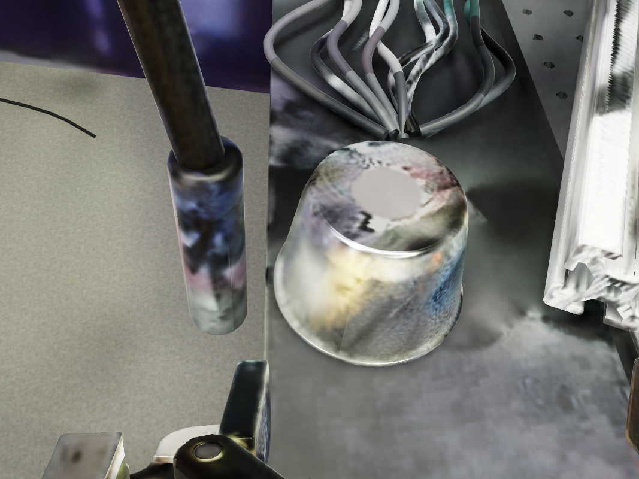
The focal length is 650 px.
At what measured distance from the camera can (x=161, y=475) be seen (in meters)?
0.12

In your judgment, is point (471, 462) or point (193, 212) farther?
point (193, 212)

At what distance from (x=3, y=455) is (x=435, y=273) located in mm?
1029

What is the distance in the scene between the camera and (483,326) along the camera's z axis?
10.58 inches

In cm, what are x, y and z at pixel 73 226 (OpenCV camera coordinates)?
(-50.8, -2.8, 133.5)

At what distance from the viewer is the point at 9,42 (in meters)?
1.61

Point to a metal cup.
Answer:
[385, 269]

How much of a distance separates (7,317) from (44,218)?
0.797 ft

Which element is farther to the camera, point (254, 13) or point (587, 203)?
point (254, 13)

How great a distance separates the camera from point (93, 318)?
1.20 m

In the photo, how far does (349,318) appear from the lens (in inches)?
9.38

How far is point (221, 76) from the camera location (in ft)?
5.32

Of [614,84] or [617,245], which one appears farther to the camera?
[614,84]

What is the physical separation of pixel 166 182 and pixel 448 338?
1242mm

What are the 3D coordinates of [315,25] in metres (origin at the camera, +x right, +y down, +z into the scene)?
(-0.003, -0.128, 0.391)

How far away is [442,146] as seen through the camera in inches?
13.12

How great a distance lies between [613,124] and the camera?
273mm

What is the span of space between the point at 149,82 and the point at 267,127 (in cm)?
136.6
